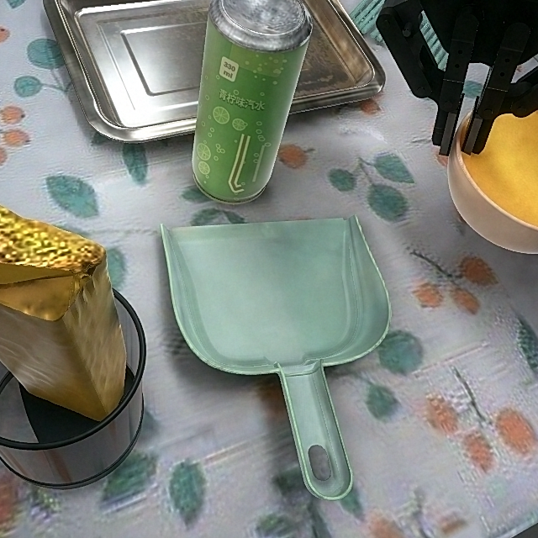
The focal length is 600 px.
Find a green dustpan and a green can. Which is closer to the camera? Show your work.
Green dustpan: at (301, 328), depth ≈ 39.2 cm
Green can: at (261, 95), depth ≈ 34.7 cm
Depths: 34.7 < 39.2
Answer: green can
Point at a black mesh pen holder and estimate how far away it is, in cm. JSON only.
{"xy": [76, 456], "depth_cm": 27.1}
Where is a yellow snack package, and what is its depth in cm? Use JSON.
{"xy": [23, 276], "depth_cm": 19.5}
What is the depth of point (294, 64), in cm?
33.9
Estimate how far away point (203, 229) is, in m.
0.417
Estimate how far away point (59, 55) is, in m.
0.479
